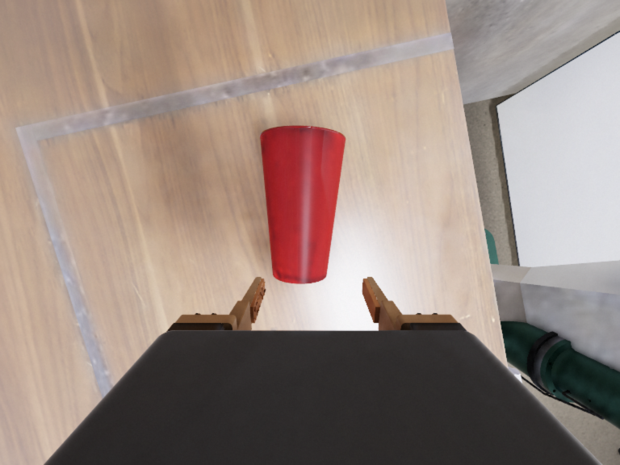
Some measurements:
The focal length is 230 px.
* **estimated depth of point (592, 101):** 75cm
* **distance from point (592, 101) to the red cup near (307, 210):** 115cm
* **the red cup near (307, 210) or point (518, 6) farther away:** Point (518, 6)
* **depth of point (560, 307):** 48cm
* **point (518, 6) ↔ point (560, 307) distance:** 70cm
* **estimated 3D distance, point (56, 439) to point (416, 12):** 64cm
